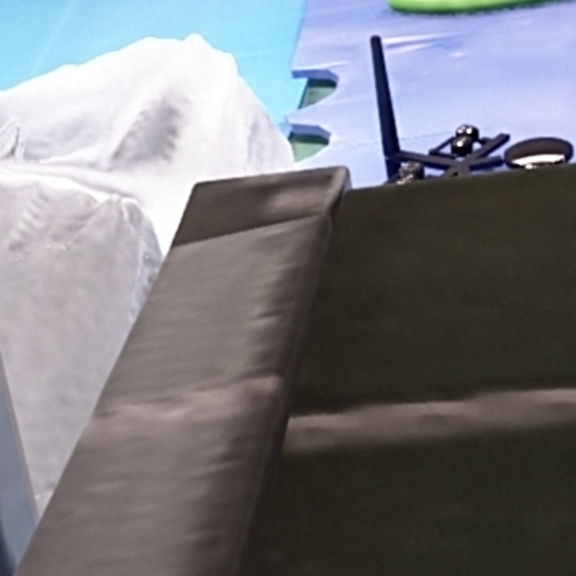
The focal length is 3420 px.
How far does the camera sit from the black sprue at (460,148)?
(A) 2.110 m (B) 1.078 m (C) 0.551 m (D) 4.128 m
(B)
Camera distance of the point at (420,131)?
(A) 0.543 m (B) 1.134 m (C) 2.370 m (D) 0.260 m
(B)
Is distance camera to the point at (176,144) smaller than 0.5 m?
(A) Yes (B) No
(B)
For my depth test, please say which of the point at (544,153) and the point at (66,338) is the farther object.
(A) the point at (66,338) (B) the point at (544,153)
(B)
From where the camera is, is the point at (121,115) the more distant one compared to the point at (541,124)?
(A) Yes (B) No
(B)
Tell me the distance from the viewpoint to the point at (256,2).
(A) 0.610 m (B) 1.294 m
(B)
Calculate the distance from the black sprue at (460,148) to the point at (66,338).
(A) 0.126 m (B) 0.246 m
(B)
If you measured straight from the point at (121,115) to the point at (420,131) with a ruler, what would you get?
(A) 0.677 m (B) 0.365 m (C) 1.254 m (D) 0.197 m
(D)
